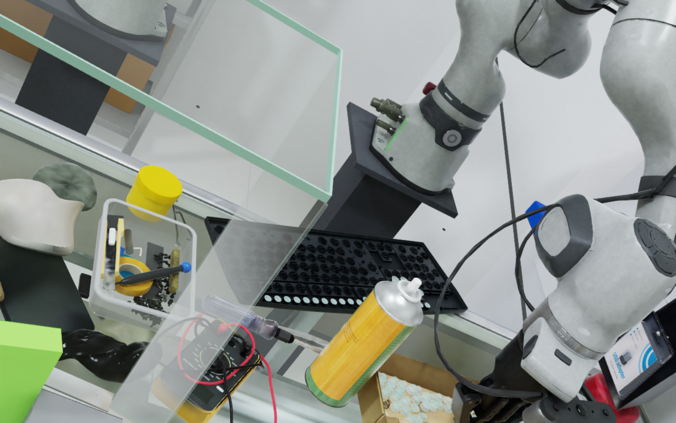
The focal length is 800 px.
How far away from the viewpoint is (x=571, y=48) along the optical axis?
52.43 inches

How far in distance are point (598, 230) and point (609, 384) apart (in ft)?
1.63

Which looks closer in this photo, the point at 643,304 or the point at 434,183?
the point at 643,304

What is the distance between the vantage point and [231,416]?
0.81 metres

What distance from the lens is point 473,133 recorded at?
1448 millimetres

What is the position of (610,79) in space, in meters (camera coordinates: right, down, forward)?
(0.326, -0.157, 0.960)

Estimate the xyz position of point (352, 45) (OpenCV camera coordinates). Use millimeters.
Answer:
(51, -578, 2805)

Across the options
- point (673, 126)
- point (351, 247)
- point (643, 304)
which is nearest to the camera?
point (643, 304)

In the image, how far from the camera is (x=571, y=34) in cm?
129.7

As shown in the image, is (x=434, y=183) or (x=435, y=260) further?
(x=434, y=183)

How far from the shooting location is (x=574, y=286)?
0.86 m

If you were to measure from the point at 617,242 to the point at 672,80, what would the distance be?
0.731 ft

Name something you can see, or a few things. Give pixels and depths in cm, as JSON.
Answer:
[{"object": "spray can", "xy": [333, 380], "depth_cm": 92.0}, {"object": "clear handled screwdriver", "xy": [263, 328], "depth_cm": 95.3}]

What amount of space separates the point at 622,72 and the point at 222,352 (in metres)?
0.56

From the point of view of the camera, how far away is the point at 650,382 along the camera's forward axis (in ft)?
3.98

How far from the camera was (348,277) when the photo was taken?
1.15m

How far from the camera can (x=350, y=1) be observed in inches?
106.74

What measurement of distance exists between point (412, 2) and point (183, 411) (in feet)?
7.12
